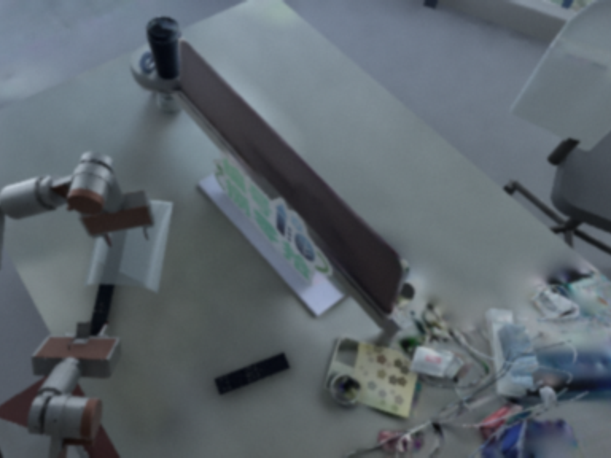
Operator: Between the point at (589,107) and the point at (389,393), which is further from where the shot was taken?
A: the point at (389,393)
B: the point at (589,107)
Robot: B
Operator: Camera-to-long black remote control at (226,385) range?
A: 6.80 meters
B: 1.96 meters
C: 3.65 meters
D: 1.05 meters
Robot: D
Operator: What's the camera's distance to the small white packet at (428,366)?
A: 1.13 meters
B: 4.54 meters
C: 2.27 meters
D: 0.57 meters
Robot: A
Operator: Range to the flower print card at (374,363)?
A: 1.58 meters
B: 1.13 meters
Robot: B
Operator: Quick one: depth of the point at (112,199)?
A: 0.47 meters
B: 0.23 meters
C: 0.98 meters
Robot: C
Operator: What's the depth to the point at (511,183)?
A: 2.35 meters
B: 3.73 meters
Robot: A
